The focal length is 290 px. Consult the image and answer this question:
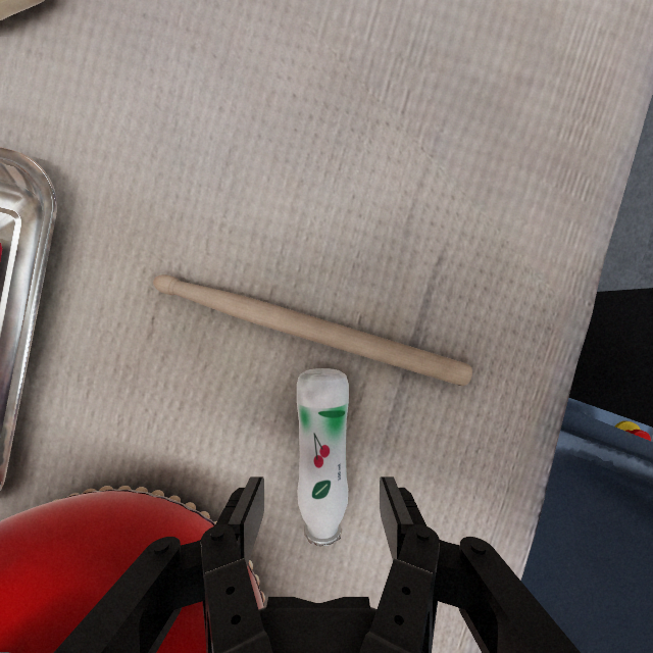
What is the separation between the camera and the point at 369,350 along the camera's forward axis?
0.668ft

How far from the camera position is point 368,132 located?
8.38 inches

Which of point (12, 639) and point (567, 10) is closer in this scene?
point (12, 639)

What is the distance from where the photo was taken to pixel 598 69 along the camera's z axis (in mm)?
211

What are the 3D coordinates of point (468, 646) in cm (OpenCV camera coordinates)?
(11.3, 25.4, 23.2)

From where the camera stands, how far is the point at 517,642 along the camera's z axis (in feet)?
0.259

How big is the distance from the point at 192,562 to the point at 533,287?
0.839ft

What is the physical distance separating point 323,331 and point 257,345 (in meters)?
0.054

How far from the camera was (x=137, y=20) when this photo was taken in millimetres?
208

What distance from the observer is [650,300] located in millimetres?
309

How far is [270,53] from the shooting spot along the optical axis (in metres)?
0.210

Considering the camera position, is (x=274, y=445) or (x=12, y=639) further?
(x=274, y=445)

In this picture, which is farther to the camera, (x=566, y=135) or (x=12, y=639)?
(x=566, y=135)

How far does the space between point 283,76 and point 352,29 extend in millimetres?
60

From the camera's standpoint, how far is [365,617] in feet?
0.273

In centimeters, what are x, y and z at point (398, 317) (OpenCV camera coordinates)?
(5.4, -0.6, 21.8)

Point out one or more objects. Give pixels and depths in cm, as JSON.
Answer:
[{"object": "wooden drumstick", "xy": [310, 327], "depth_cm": 20.2}]

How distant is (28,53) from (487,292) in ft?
1.222
